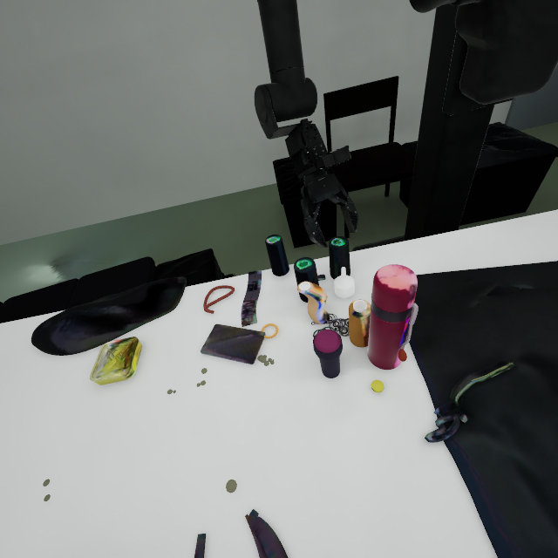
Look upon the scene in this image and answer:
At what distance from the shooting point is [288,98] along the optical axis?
60.1 centimetres

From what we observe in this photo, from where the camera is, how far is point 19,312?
117.6cm

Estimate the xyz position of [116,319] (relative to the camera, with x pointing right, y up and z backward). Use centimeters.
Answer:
(-44.3, -11.0, -78.2)

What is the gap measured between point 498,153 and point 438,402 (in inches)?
71.22

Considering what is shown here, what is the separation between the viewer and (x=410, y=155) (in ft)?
6.043

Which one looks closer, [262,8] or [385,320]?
[385,320]

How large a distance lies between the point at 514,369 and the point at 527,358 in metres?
0.036

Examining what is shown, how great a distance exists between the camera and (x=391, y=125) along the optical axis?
6.505ft

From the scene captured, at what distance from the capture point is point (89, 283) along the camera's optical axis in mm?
1228

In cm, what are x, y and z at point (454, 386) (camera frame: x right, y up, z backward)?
(32.1, -19.7, -52.4)

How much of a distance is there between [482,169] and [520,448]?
169.4 cm

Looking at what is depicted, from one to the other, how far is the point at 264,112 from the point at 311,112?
4.51 inches

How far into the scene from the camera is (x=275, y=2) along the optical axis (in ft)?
1.756

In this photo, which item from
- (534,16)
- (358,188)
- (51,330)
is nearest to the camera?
(534,16)

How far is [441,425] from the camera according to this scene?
1.586 ft

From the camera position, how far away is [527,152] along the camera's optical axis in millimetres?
1649

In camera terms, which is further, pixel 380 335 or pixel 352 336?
pixel 352 336
